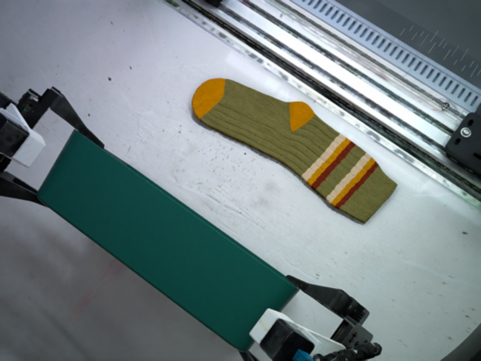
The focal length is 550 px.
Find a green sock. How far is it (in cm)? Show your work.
Location: (341, 160)
Edges: (205, 81), (388, 198)
Size in pixels = √((388 − 205)² + (198 − 81)²) = 217 px
True size ≈ 32.5 cm
Depth = focal length × true size / size in pixels = 550 × 32.5 / 217 = 82.4 cm
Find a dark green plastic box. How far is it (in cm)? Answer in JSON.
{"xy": [206, 279], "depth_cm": 56.0}
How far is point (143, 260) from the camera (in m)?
0.572
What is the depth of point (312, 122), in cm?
82.6
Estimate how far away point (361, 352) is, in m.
0.463
